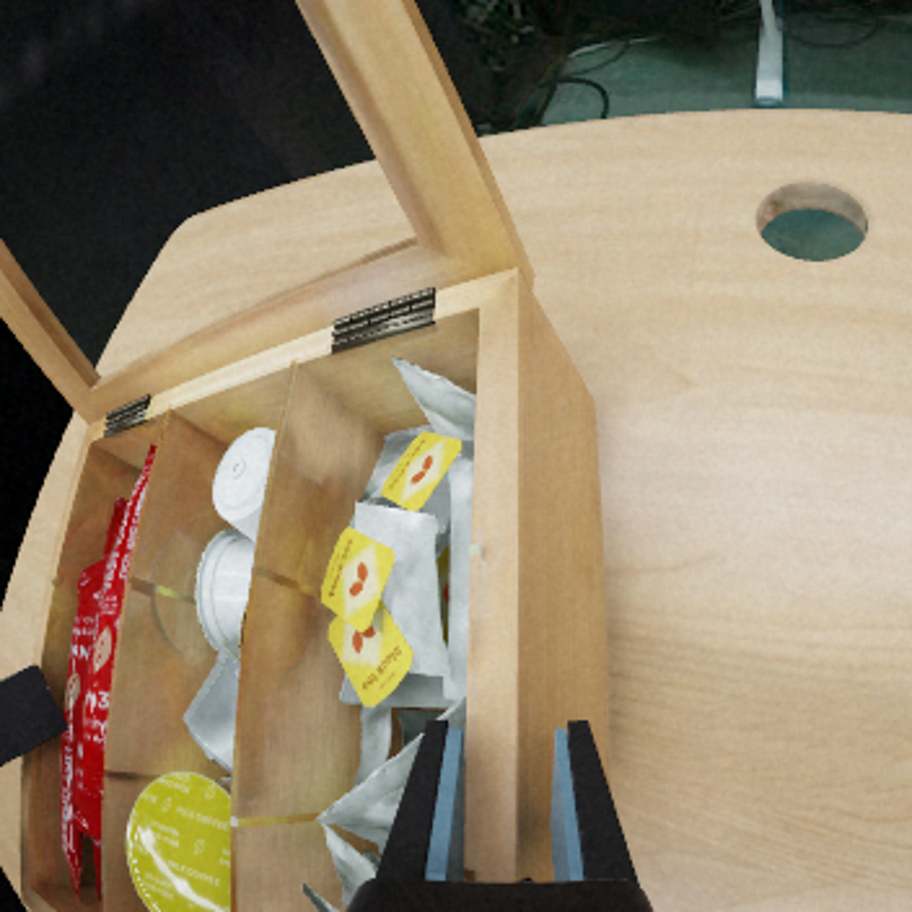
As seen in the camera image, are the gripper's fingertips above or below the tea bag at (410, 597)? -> below
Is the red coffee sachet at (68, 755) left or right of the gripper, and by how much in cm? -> left: 18.1 cm
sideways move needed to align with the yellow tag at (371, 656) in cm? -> left: 3.9 cm
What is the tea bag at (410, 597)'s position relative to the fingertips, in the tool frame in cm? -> left: 2.7 cm, up: 1.8 cm and forward: 5.2 cm
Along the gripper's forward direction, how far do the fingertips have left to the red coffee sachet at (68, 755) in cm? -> 5.0 cm
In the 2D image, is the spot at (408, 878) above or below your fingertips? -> below
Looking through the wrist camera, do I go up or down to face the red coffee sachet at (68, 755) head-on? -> down
